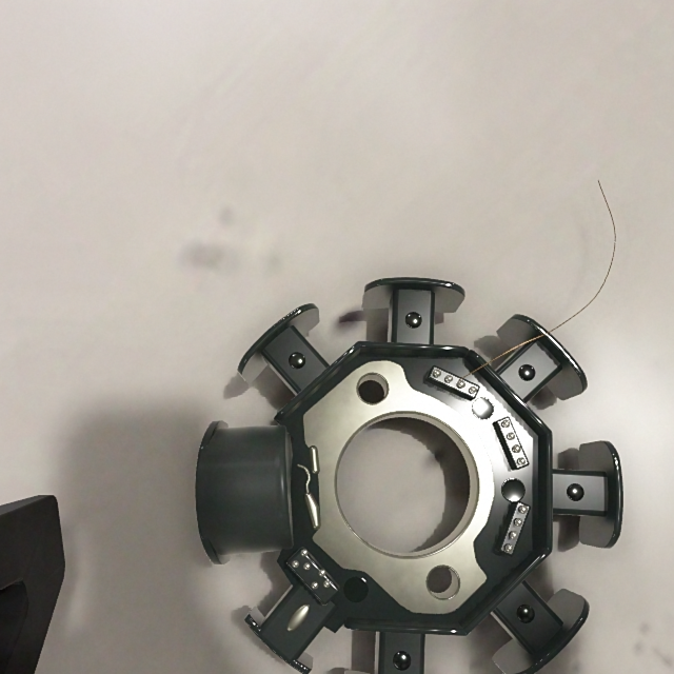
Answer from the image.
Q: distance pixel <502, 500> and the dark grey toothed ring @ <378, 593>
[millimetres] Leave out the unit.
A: 31
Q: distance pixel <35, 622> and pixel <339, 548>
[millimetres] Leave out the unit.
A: 64
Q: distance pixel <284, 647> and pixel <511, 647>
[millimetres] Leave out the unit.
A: 49
